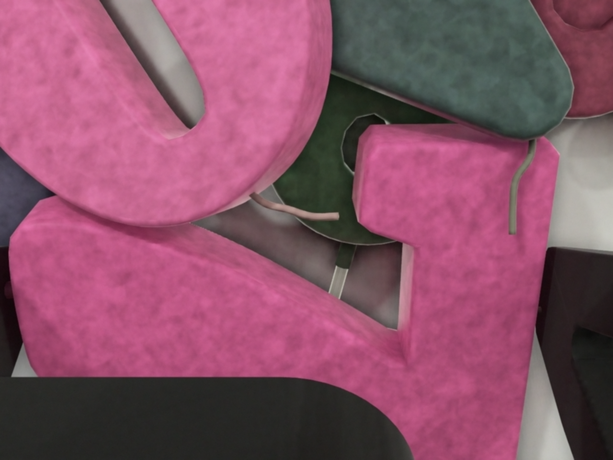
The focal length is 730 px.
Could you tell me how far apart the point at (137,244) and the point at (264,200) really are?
roughly 1.9 cm
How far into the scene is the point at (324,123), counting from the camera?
roughly 10.7 cm
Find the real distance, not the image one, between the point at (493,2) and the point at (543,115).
roughly 1.5 cm
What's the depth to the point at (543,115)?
roughly 8.9 cm
